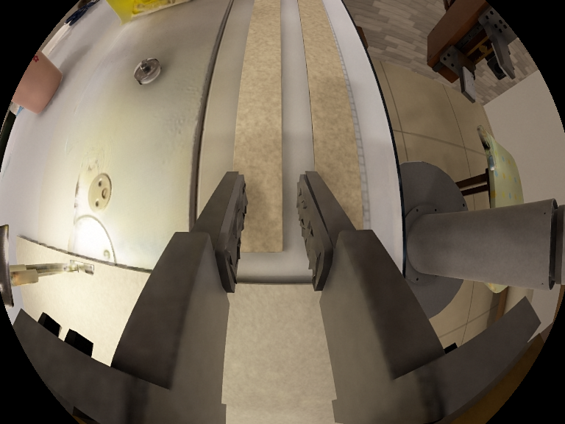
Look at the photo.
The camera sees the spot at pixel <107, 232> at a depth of 3.5 inches.
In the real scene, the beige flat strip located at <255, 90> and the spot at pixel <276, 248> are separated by 3.4 inches, point to point.
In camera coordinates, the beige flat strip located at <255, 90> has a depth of 3.9 inches.
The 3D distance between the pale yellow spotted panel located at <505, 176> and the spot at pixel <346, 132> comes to 35.2 inches.
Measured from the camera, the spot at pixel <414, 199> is 20.8 inches away.
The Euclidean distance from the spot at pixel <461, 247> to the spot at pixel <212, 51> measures 19.9 inches.
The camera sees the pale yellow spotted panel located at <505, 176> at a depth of 16.7 inches.
